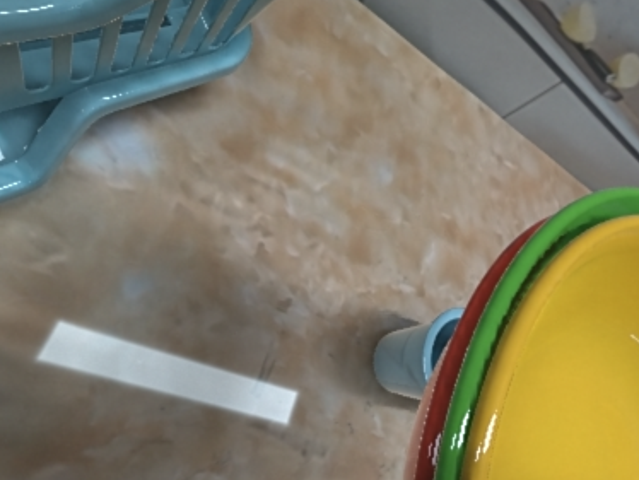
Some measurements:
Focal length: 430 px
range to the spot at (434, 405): 3 inches.
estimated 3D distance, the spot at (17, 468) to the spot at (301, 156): 11 inches.
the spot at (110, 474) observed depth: 11 inches.
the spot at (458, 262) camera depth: 18 inches.
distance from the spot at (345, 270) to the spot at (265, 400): 5 inches.
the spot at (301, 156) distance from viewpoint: 15 inches.
